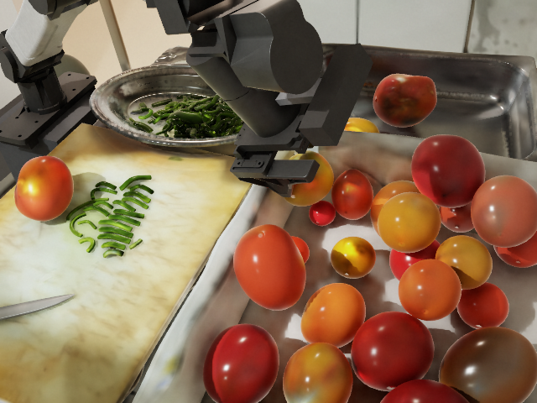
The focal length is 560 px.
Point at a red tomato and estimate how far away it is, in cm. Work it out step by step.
Position in the image: (249, 349)
Opposite edges: (204, 363), (279, 363)
Size in the image = 279 - 204 = 75 px
True size: about 6.8 cm
Depth = focal length * true size / size in the image = 560 * 6.8 / 75 = 50.8 cm
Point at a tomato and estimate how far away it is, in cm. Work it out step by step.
Position in the image: (502, 196)
Opposite edges: (503, 175), (503, 247)
Size in the image = 247 - 175 = 72 px
True size: about 7.1 cm
Depth = focal length * true size / size in the image = 560 * 7.1 / 72 = 55.2 cm
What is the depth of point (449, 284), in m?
0.50
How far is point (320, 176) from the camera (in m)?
0.64
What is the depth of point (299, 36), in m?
0.43
